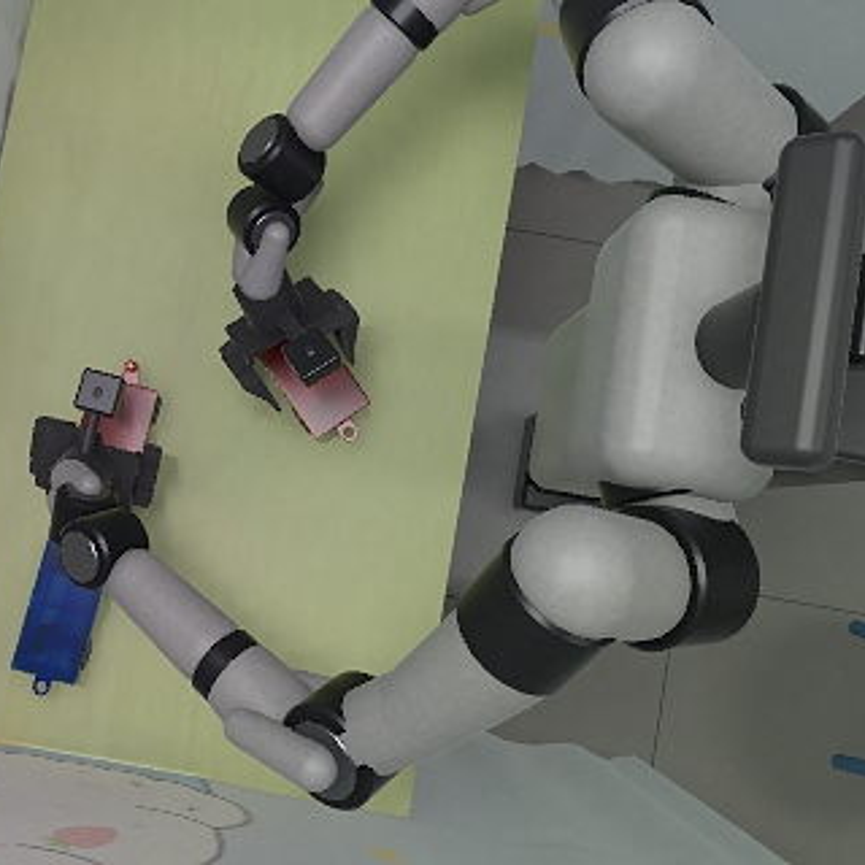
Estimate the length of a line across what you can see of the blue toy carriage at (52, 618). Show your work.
Physical size ≈ 7.6 cm
Endpoints: (27, 611), (93, 631)
Apparent size = √((93 - 27)² + (631 - 611)²) = 69 px
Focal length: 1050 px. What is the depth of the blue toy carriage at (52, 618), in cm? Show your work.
Distance from the camera = focal length × physical size / apparent size = 1050 × 7.6 / 69 = 115.7 cm
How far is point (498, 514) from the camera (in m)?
1.731
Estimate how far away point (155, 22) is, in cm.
125.0
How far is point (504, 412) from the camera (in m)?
1.745
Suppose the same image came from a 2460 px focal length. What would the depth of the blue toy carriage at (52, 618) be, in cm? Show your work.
Distance from the camera = focal length × physical size / apparent size = 2460 × 7.6 / 69 = 271.0 cm
